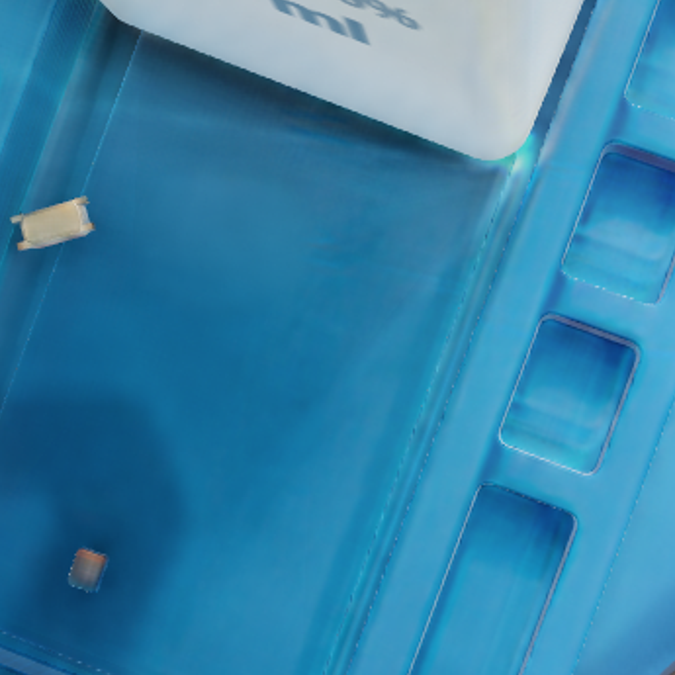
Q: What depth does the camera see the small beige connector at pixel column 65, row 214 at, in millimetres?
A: 156 mm
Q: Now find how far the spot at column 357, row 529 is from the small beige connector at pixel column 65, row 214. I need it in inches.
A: 1.9 in
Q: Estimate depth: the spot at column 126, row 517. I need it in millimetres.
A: 156 mm
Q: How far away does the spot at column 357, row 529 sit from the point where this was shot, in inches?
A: 6.0 in
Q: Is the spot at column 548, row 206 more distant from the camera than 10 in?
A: no
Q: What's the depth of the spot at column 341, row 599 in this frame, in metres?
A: 0.152 m
